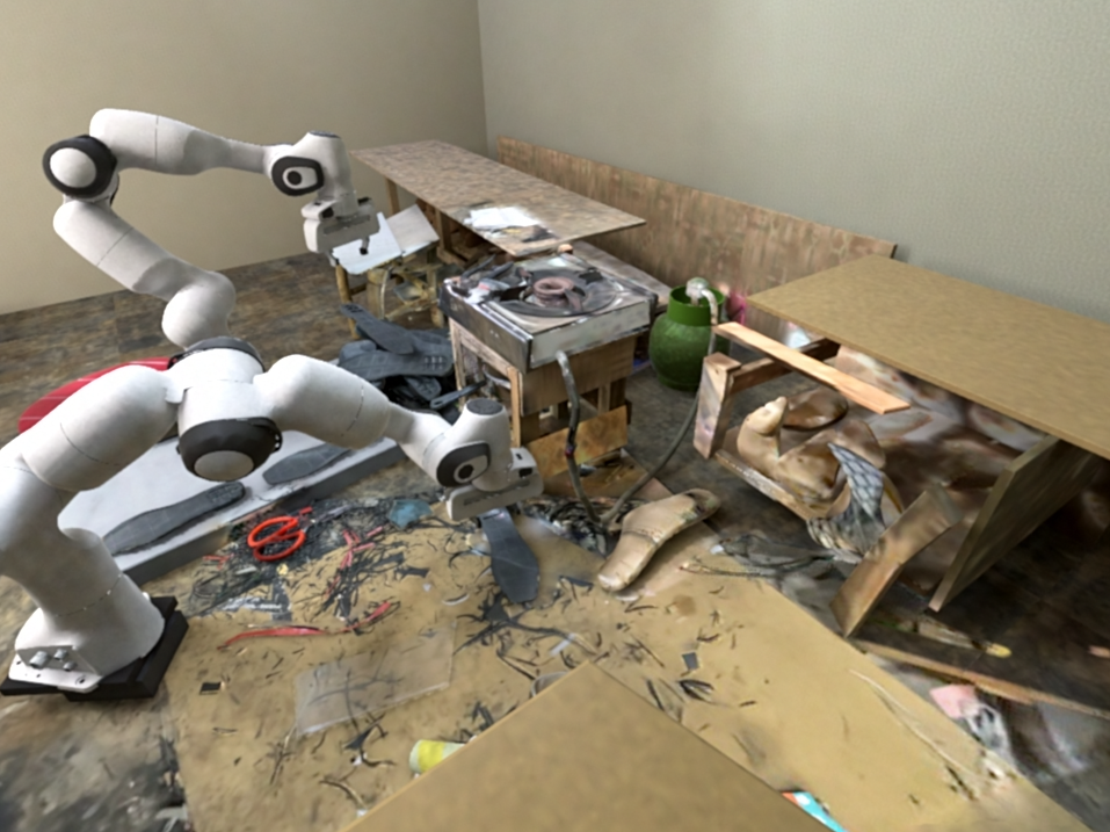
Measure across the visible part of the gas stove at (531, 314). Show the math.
Physical span ≈ 37.4 cm
Edges: (468, 331), (642, 287)
Span in the image = sqrt((642 - 468)^2 + (331 - 287)^2) = 179 px
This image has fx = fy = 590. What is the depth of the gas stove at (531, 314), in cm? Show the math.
Distance from the camera = focal length * physical span / span in the image = 590 * 37.4 / 179 = 123.3 cm
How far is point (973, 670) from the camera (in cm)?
101.3
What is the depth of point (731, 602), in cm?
113.4
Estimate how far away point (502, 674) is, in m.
1.02
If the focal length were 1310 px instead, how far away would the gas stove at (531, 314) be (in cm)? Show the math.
Distance from the camera = focal length * physical span / span in the image = 1310 * 37.4 / 179 = 273.7 cm
